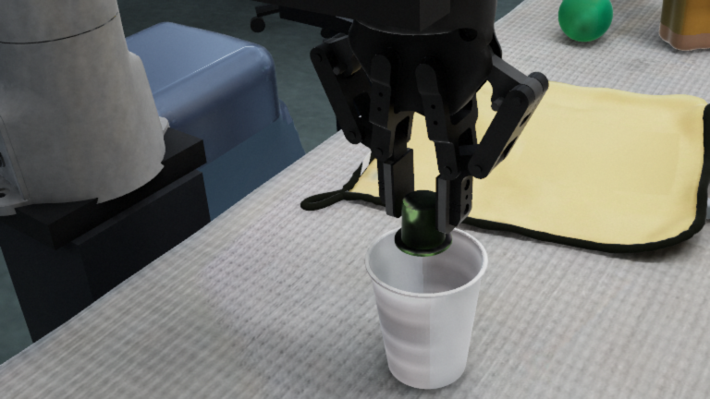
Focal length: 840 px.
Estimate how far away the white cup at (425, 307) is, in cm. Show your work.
True size ≈ 5.9 cm
Edge pixels: (377, 307), (475, 309)
Size in pixels = sqrt((475 - 377)^2 + (309 - 307)^2) = 98 px
Distance from the camera = focal length * true size / size in pixels = 840 * 5.9 / 98 = 50.6 cm
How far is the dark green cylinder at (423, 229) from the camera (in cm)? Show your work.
True size ≈ 3.9 cm
Edge pixels: (423, 190), (423, 256)
Size in pixels = 256 - 190 = 66 px
Distance from the camera = focal length * true size / size in pixels = 840 * 3.9 / 66 = 49.6 cm
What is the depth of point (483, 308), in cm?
59.6
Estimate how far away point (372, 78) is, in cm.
44.3
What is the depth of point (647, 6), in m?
1.081
